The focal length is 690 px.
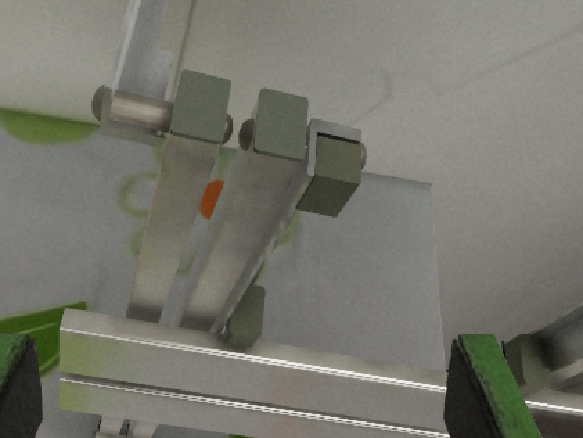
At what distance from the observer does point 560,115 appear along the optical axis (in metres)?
0.662

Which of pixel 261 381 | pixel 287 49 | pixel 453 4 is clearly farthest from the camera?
pixel 287 49

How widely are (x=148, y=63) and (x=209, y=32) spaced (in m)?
0.409

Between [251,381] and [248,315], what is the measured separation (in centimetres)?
4.2

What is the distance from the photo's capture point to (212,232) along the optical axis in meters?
0.220

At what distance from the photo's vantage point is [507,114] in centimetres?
66.1

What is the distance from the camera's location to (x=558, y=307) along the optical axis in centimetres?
102.4

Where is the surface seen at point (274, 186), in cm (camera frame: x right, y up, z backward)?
(-0.4, 0.9, -18.0)

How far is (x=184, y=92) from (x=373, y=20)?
1.395 ft

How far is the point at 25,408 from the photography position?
13.7 centimetres

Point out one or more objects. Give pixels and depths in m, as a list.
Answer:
- silver metal folding stool (205, 384): 0.293 m

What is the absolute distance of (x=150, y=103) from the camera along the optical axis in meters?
0.169

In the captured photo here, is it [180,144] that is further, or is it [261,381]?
[261,381]

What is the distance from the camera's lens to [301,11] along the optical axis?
554mm

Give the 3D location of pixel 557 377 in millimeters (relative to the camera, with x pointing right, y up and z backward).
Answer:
(111, -66, -296)

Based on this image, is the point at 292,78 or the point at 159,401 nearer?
the point at 159,401

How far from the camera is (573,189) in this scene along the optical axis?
0.767m

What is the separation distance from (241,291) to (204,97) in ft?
0.278
